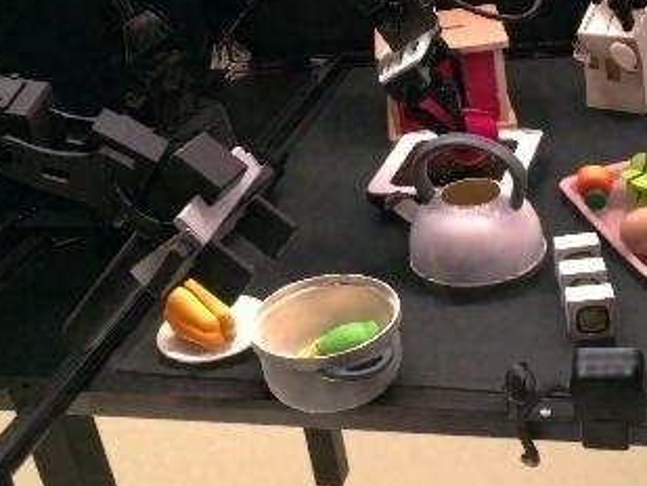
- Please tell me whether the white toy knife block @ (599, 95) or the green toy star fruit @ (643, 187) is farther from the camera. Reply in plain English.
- The white toy knife block is further away.
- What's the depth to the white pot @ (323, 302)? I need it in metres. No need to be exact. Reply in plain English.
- 0.84 m from the camera.
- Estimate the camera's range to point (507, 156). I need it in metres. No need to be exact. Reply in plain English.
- About 0.86 m from the camera.
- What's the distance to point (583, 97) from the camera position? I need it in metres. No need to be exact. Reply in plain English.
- Roughly 1.23 m.
